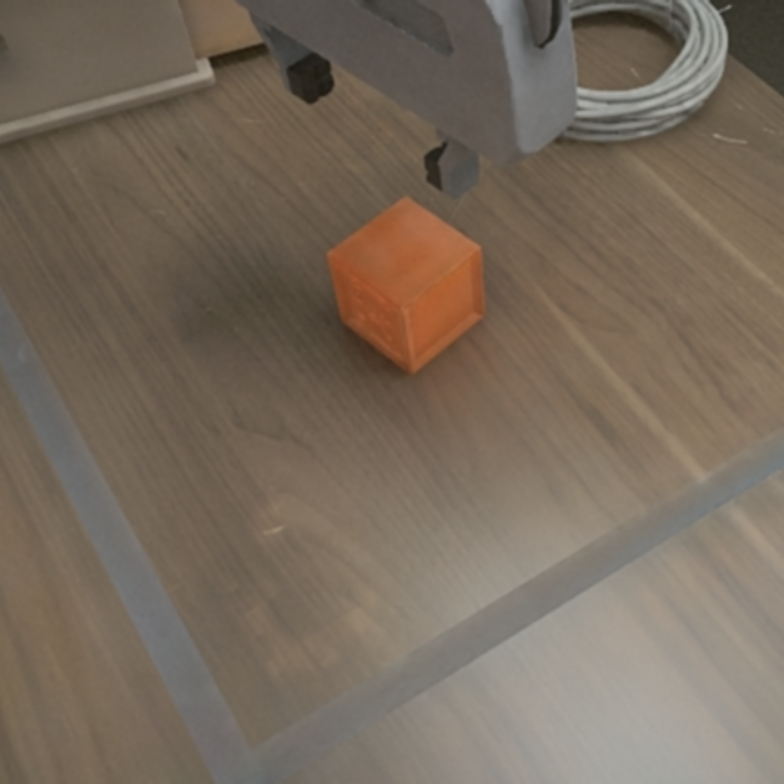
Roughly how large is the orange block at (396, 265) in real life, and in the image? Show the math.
Real size ≈ 7.4 cm
Edges: (364, 226), (456, 339)
Size in the image = √((456 - 364)² + (339 - 226)²) = 146 px
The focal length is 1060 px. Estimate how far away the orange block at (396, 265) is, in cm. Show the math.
Distance = focal length × real size / size in the image = 1060 × 7.4 / 146 = 53.7 cm
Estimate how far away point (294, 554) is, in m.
0.478
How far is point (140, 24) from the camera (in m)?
0.625
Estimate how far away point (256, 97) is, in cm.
66.5
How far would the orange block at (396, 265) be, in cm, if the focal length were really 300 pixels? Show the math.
Distance = focal length × real size / size in the image = 300 × 7.4 / 146 = 15.2 cm
